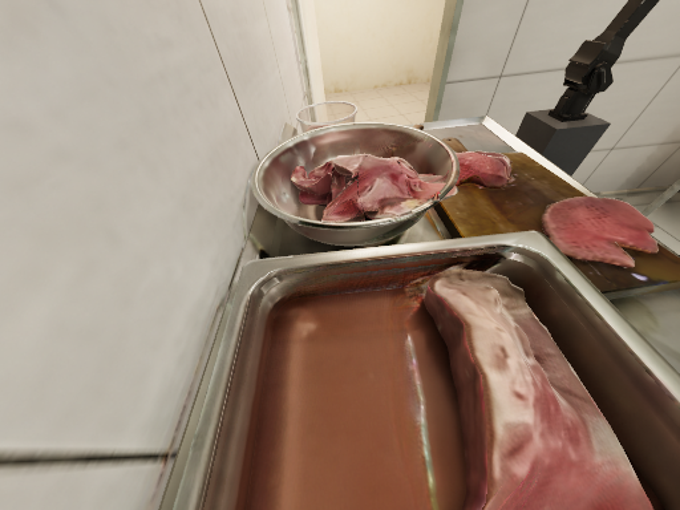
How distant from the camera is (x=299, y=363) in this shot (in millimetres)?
225

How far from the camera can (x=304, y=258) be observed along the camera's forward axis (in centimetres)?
24.4

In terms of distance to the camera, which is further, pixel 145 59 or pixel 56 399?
pixel 145 59

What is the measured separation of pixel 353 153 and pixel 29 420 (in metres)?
0.541

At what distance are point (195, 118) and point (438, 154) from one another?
36.0 cm

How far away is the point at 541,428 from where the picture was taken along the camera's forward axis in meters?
0.146

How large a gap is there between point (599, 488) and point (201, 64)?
1.739 feet

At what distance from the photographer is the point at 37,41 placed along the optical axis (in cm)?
12.3

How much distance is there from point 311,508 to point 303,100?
1.380 meters

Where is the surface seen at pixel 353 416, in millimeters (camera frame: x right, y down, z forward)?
(12, 139, 192)

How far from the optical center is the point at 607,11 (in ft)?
3.078

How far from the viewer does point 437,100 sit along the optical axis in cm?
115.2

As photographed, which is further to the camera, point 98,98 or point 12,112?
point 98,98

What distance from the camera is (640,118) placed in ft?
4.149

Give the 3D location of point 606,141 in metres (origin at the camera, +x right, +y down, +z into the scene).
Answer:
(1.613, -0.688, 1.354)

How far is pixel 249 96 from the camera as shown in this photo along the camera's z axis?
0.420 metres

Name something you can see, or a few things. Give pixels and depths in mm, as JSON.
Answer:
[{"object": "meat joint", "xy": [525, 465], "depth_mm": 135}, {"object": "steel bowl", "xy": [339, 141], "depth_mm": 493}, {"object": "pink raw meat slice", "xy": [566, 223], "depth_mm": 335}, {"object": "clear plastic tub", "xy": [341, 112], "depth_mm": 579}]
